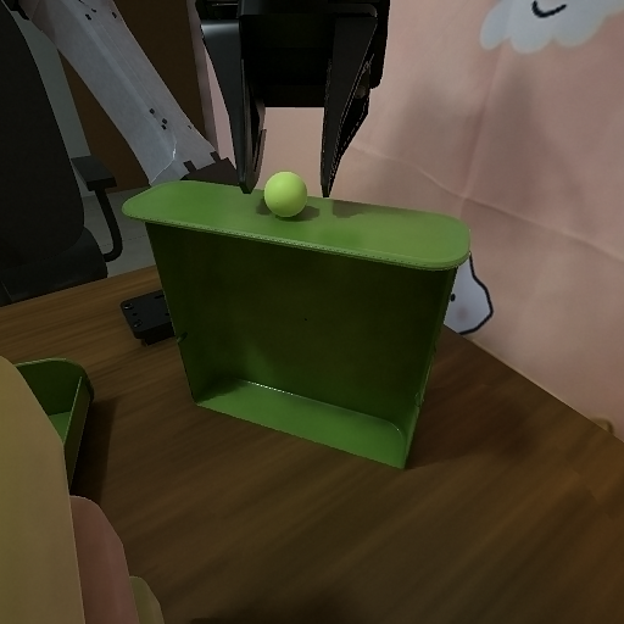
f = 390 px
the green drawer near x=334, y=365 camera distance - 32.5 cm
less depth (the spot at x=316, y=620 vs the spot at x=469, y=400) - the spot at x=316, y=620
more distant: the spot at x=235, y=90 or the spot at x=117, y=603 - the spot at x=235, y=90
